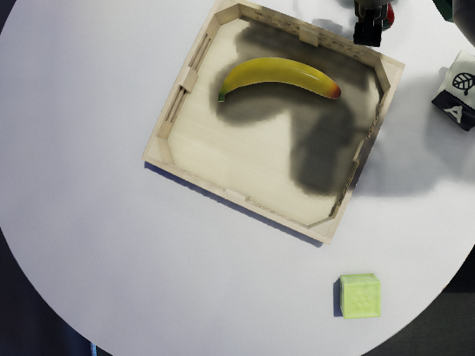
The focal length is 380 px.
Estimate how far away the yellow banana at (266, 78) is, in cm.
56.1
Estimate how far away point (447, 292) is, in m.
1.290
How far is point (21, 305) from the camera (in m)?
0.923
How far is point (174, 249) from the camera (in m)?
0.586
